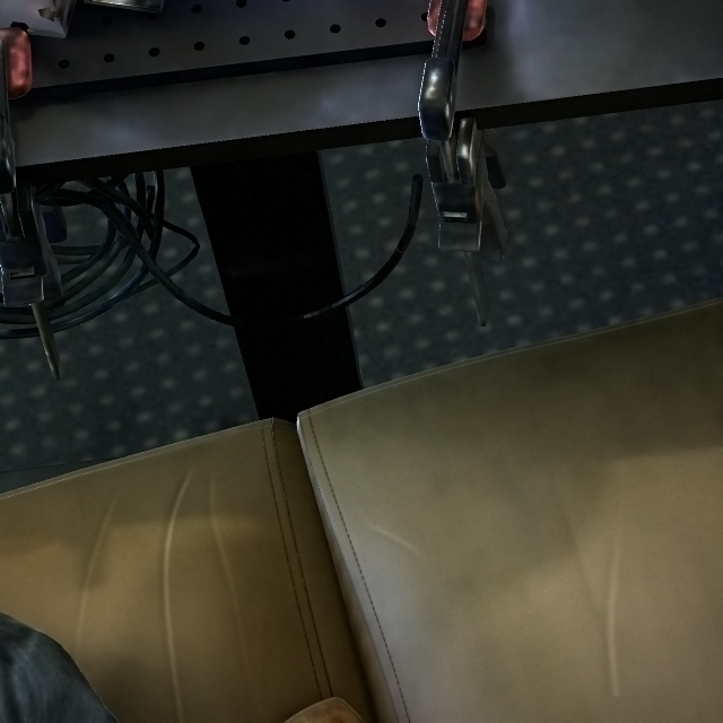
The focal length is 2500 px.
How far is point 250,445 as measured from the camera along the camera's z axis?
1.618 metres

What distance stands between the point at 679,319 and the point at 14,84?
492mm

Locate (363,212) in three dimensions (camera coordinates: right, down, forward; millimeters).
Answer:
(1, -131, 2208)

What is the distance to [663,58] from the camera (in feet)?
4.511

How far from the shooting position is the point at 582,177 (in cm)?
220.4

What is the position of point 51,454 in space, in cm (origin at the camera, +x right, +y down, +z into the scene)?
(-26.4, 7.9, 212.7)

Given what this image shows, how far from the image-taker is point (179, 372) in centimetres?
215.2

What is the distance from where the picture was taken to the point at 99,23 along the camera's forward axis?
140.4cm

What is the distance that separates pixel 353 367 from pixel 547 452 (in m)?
0.266

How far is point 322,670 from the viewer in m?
1.542

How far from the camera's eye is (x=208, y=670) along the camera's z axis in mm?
1516

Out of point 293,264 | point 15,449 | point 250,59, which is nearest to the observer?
point 250,59

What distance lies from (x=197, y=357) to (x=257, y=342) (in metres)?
0.410

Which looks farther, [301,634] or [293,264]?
[293,264]

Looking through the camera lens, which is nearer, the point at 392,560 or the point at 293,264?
the point at 392,560

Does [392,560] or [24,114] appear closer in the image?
[24,114]

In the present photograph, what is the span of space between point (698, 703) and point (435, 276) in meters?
0.762

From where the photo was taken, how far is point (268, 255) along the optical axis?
1647 millimetres

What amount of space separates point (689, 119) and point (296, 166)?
752 millimetres

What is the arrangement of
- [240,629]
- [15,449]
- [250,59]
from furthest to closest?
[15,449] → [240,629] → [250,59]

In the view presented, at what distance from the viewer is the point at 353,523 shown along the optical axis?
1580 millimetres

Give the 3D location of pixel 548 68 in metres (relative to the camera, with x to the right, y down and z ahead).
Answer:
(0.103, -0.161, 1.379)

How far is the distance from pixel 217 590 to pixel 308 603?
0.059 metres
